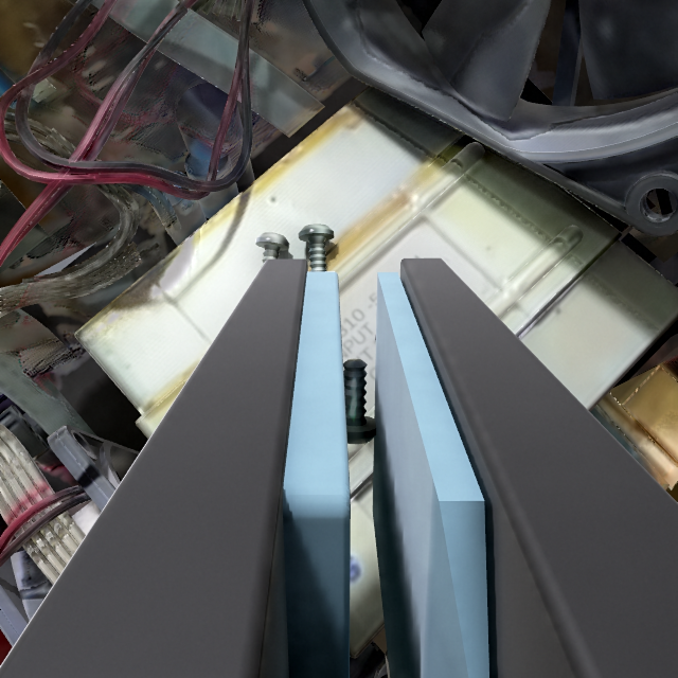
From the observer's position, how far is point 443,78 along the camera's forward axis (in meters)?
0.110

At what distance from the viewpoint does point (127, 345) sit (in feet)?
0.320

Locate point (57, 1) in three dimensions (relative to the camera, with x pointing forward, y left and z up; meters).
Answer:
(0.136, 0.059, 0.071)

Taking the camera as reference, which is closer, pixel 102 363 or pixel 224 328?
pixel 224 328

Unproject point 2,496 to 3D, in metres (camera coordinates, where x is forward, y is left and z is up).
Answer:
(0.098, 0.051, -0.024)

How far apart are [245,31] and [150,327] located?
49mm

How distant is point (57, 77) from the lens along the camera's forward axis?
15.0 centimetres

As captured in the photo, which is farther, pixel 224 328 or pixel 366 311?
pixel 366 311

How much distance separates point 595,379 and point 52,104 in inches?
5.35

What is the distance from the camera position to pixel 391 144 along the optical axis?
0.354 feet

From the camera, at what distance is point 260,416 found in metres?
0.033

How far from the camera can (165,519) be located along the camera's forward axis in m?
0.025

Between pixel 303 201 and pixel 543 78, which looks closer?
pixel 303 201

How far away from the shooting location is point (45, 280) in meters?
0.160

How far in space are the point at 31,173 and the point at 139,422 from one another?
0.037 metres

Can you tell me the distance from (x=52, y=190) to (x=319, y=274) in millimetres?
45

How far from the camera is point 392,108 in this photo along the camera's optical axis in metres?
0.110

